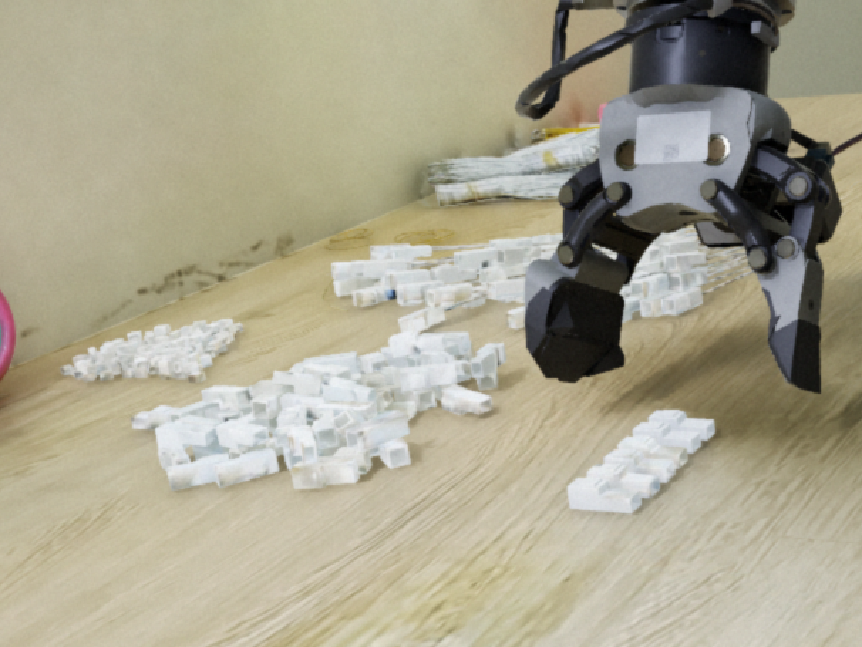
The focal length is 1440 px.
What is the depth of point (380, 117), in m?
1.145
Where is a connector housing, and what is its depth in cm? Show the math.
Pixel: (326, 468)
Edge pixels: (291, 475), (358, 471)
Size in the image = √((358 − 291)² + (475 − 471)²) = 67 px
True size ≈ 2.7 cm
Distance = focal length × true size ÷ size in the image = 1440 × 2.7 ÷ 67 = 58.0 cm
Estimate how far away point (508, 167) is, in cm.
116.6
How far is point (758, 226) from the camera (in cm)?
55.3
